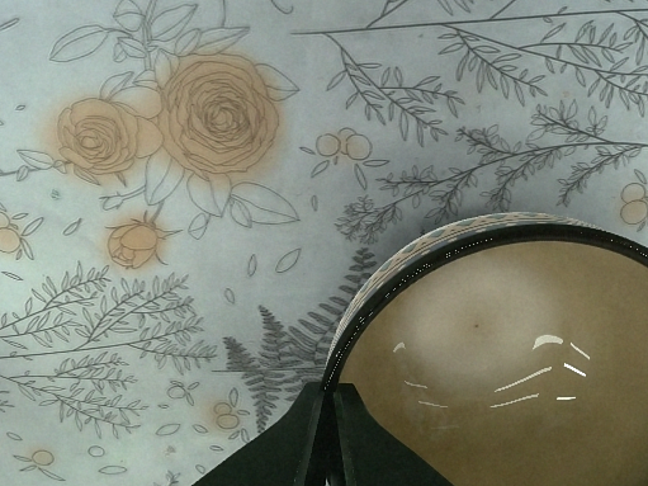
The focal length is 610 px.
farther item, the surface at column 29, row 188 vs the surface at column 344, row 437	the surface at column 29, row 188
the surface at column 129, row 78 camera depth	7.8 inches
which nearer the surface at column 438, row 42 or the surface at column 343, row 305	the surface at column 438, row 42
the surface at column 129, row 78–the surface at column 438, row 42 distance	4.0 inches
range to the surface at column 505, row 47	7.8 inches
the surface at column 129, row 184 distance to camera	8.4 inches
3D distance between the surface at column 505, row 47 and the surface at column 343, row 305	4.3 inches
